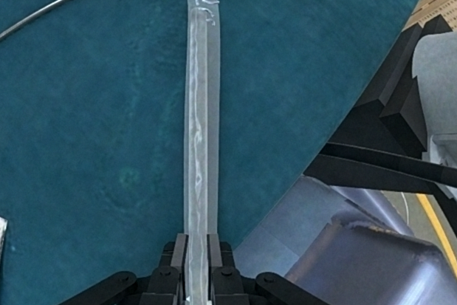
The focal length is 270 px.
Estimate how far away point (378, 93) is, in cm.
20.2
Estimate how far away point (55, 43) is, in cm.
17.3
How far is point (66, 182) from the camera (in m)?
0.172
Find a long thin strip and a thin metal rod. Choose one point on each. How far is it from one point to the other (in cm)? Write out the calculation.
Long thin strip: pixel (201, 134), depth ≈ 15.0 cm
Thin metal rod: pixel (15, 27), depth ≈ 16.5 cm
Difference in the image plane ≈ 18.6 cm
Depth difference = 16.5 - 15.0 = 1.5 cm
Straight-line distance = √(difference in the image plane² + depth difference²) = √(18.6² + 1.5²) = 18.7 cm
